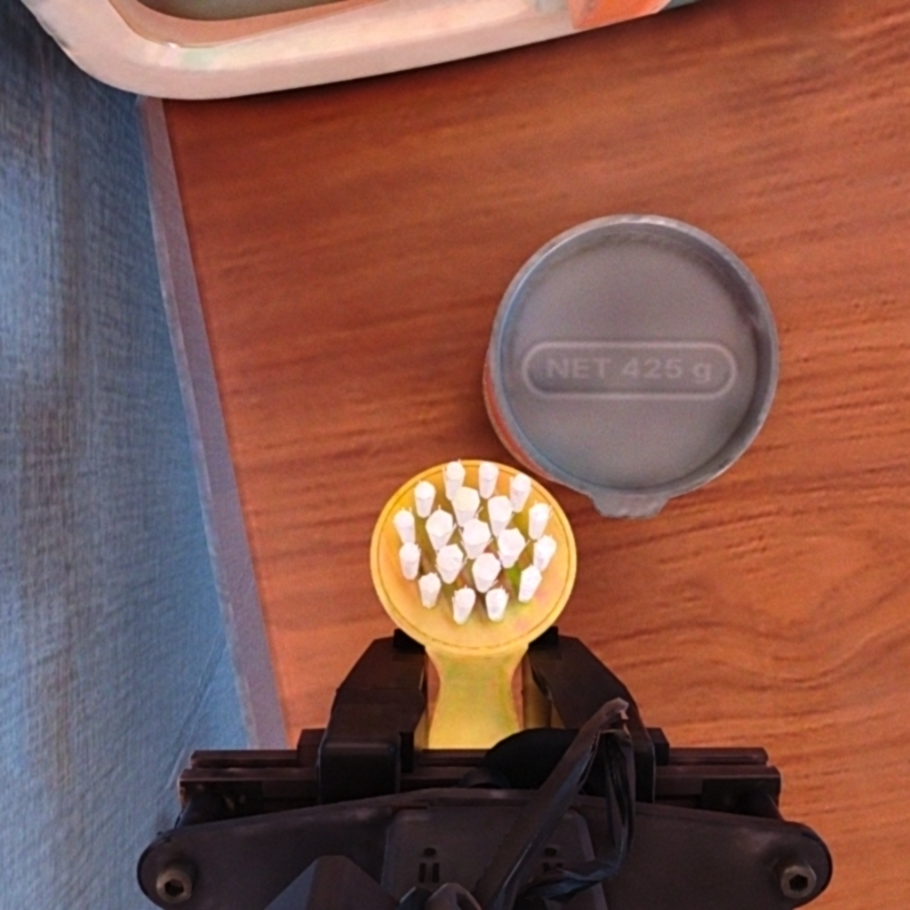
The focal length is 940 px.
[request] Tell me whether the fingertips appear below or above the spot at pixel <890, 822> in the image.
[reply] above
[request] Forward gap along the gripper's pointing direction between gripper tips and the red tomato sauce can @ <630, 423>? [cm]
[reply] 2.9 cm
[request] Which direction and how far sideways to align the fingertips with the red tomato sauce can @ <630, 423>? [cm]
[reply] right: 3.7 cm
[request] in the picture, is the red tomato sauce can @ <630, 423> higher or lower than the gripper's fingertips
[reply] higher
